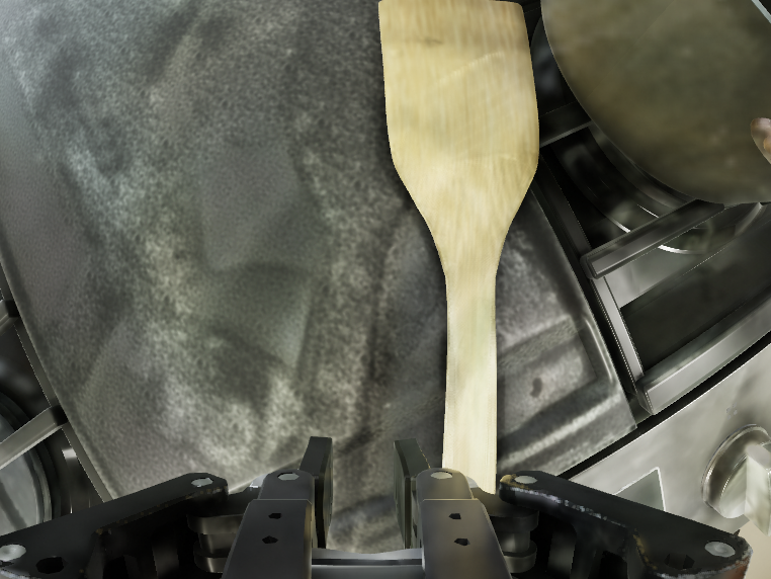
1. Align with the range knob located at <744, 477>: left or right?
right
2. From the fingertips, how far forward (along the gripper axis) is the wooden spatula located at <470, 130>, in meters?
roughly 0.021 m
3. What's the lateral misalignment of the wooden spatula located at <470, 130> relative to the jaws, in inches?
1.6 in to the right
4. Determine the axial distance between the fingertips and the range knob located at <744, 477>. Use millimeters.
roughly 34 mm
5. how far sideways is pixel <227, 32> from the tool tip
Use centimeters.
6.0 cm to the left
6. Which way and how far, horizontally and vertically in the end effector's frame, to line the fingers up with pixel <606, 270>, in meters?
0.098 m to the right, 0.068 m up
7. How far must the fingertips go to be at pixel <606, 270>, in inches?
roughly 4.8 in
